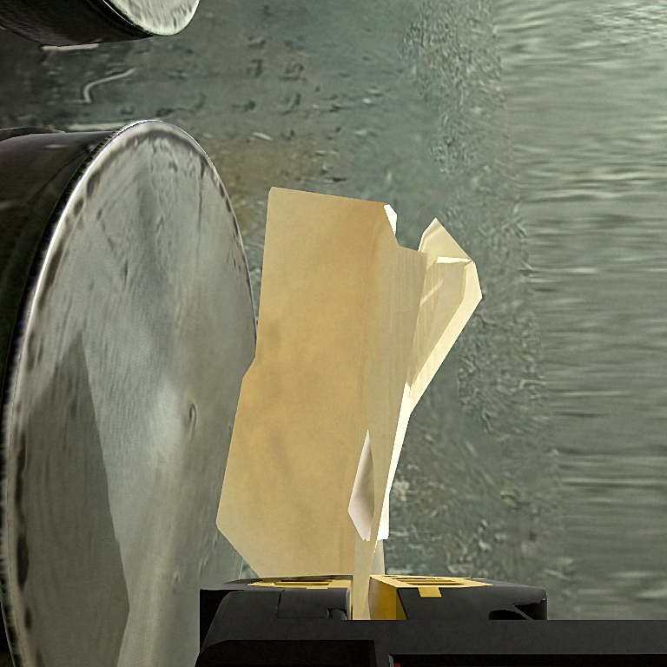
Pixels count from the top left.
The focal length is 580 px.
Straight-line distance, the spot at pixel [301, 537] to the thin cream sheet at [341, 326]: 10cm.
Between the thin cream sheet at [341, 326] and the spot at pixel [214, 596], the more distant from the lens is the thin cream sheet at [341, 326].
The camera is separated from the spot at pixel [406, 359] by 12cm.
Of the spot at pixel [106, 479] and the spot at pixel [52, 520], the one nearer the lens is the spot at pixel [52, 520].
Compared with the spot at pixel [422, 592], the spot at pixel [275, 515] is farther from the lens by 17cm.
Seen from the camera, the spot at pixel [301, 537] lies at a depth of 25cm.
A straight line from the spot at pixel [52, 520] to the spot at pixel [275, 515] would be 9cm long.
